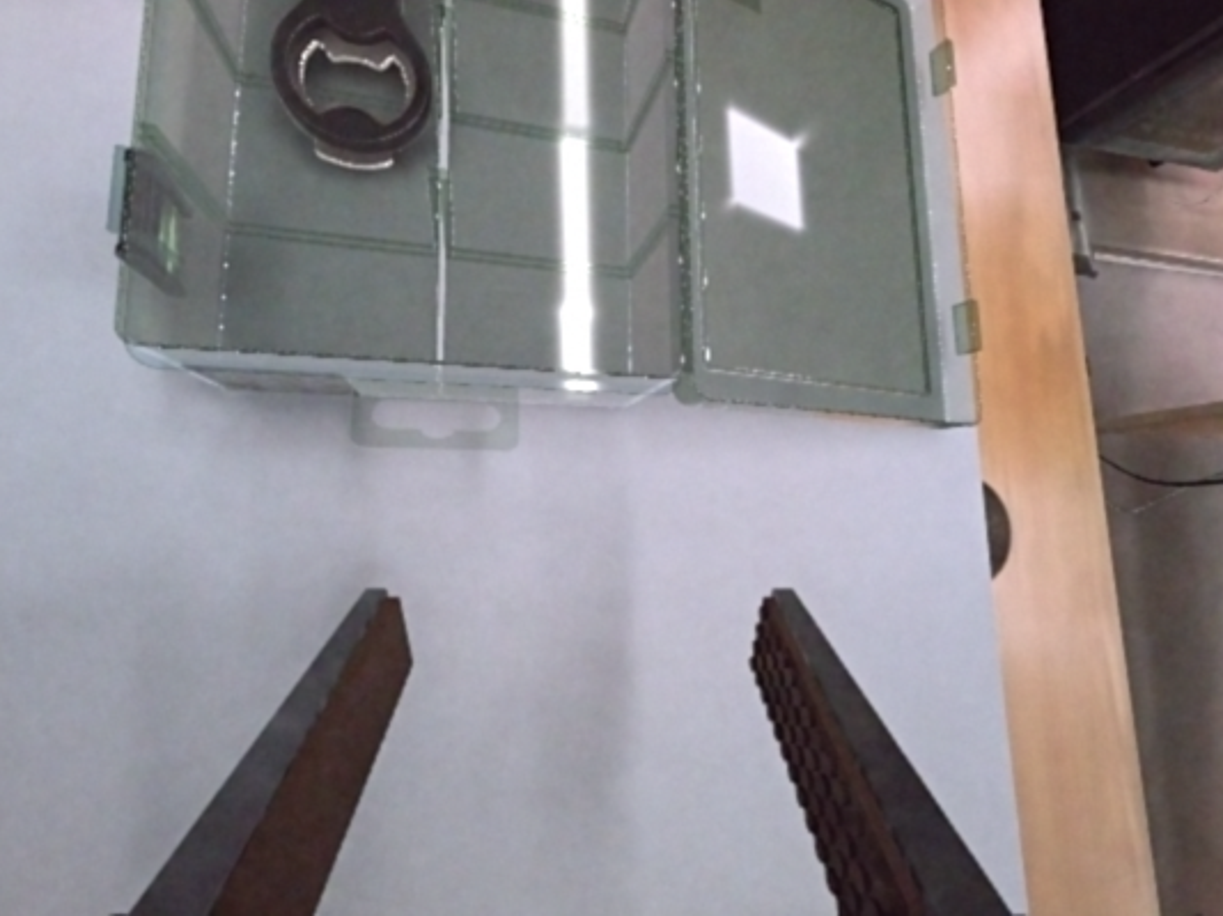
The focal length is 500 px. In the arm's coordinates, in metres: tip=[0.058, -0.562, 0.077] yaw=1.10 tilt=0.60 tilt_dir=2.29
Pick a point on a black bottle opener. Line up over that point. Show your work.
Black bottle opener: pixel (333, 24)
Spot straight below the gripper: (550, 571)
Error right in the picture ≈ -0.070 m
Error up in the picture ≈ 0.165 m
Picture right, in the arm's axes = (cos(yaw), sin(yaw)) = (cos(1.10), sin(1.10)) = (0.454, 0.891)
Picture up, in the arm's axes = (-sin(yaw), cos(yaw)) = (-0.891, 0.454)
Move = error right × picture right + error up × picture up = -0.070 × (0.454, 0.891) + 0.165 × (-0.891, 0.454) = (-0.179, 0.013) m
Goal = tip + move = (0.058, -0.562) + (-0.179, 0.013) = (-0.121, -0.549) m
Length of the move = √((-0.179)² + 0.013²) = 0.179 m
Lined up already (within 0.02 m)? 0.179 ≥ 0.02, so no
